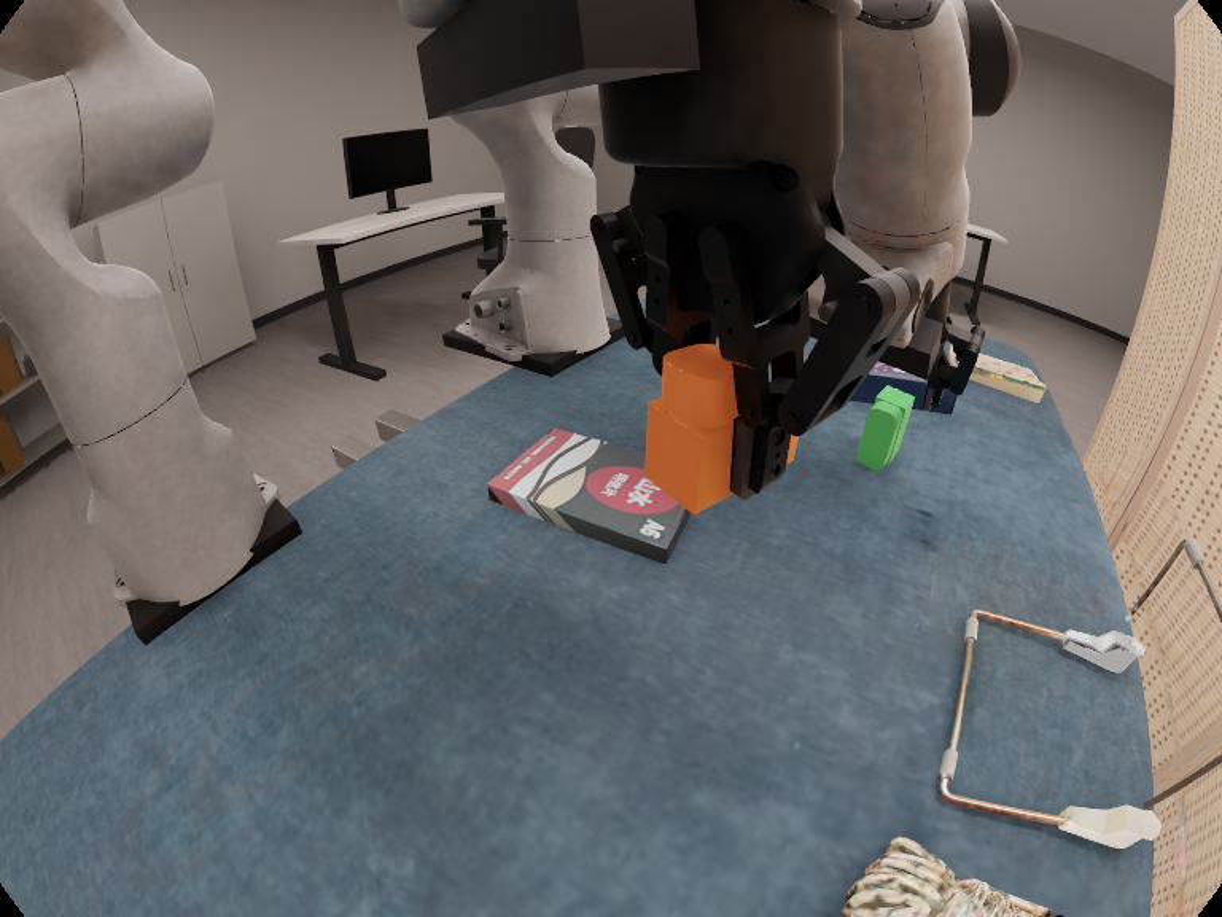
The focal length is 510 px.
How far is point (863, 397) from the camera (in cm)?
54.4
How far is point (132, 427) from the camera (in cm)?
23.1
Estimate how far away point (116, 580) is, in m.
0.282
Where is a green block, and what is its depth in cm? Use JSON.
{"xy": [885, 440], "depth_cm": 41.5}
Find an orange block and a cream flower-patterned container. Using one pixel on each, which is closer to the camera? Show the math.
Orange block: at (691, 443), depth ≈ 18.1 cm
Cream flower-patterned container: at (1014, 379), depth ≈ 57.0 cm
Depths: 18.1 < 57.0
Closer to the camera: orange block
